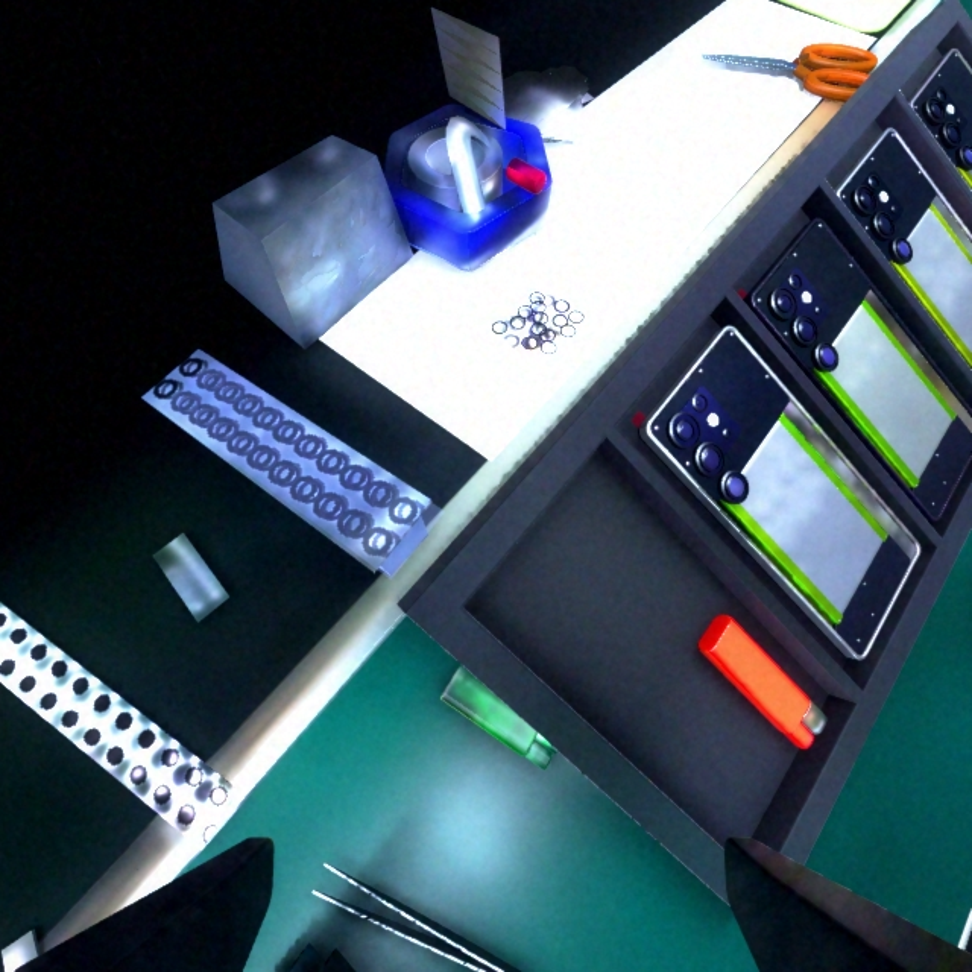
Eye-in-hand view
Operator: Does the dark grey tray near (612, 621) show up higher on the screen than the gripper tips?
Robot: Yes
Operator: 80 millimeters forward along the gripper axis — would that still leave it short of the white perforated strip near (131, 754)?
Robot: Yes
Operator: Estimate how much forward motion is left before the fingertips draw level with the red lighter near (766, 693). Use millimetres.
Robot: 134
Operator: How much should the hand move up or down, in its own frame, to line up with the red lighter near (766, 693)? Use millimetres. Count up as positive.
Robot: -14
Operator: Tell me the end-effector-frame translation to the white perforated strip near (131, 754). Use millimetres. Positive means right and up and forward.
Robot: [-179, -52, +161]
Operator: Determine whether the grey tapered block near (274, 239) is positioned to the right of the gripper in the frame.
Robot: No
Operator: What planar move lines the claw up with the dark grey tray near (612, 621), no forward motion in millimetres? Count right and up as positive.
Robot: [+53, +19]
